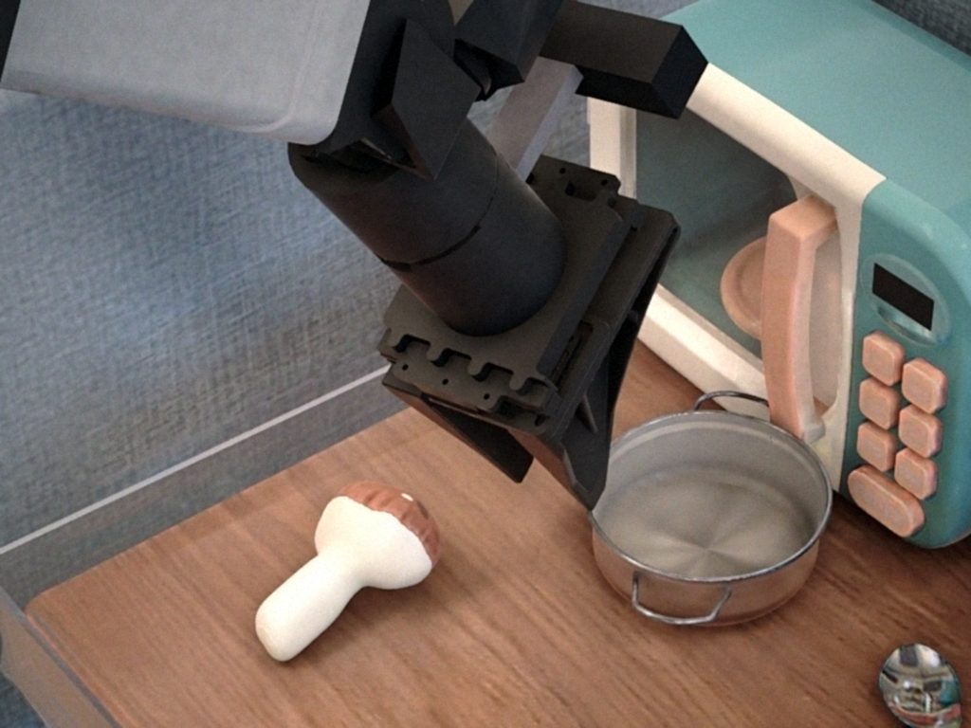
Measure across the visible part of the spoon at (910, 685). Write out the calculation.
True span ≈ 3.0 cm
Opposite edges: (879, 685), (958, 685)
Apparent span = 958 - 879 = 79 px
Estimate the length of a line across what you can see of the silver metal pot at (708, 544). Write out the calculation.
True span ≈ 9.9 cm
Opposite edges: (598, 565), (823, 464)
Apparent span = √((823 - 598)² + (565 - 464)²) = 247 px
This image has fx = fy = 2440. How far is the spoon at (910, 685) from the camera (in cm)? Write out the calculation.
Distance from the camera = focal length × true span / apparent span = 2440 × 3.0 / 79 = 92.7 cm
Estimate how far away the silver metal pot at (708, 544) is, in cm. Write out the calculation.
Distance from the camera = focal length × true span / apparent span = 2440 × 9.9 / 247 = 97.8 cm
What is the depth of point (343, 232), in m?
1.10
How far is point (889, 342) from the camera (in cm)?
92.4
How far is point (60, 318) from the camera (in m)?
1.03
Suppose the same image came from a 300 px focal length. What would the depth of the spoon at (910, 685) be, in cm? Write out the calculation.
Distance from the camera = focal length × true span / apparent span = 300 × 3.0 / 79 = 11.4 cm
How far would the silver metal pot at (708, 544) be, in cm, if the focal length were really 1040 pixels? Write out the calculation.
Distance from the camera = focal length × true span / apparent span = 1040 × 9.9 / 247 = 41.7 cm
